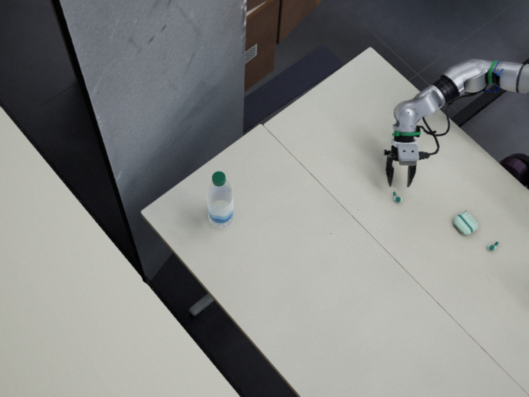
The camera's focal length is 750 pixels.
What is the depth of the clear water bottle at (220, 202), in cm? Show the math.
True size ≈ 6.1 cm
Endpoints: (207, 204), (233, 202)
Size in the image = √((233 − 207)² + (204 − 202)²) = 26 px
Depth = focal length × true size / size in the image = 750 × 6.1 / 26 = 176.0 cm
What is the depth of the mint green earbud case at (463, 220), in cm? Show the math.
True size ≈ 5.5 cm
Endpoints: (458, 214), (473, 231)
Size in the image = √((473 − 458)² + (231 − 214)²) = 23 px
Depth = focal length × true size / size in the image = 750 × 5.5 / 23 = 179.3 cm
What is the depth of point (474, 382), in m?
1.720
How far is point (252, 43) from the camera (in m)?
2.696
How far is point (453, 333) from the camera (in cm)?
176.8
